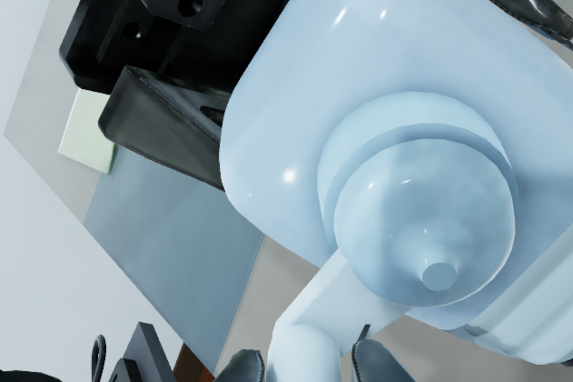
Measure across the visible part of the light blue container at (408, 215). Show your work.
Real size ≈ 6.7 cm
Endpoints: (267, 367), (558, 56)
Apparent size = √((558 − 267)² + (367 − 56)²) = 426 px
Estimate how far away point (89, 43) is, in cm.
17.8
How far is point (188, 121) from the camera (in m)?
0.15
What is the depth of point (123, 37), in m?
0.18
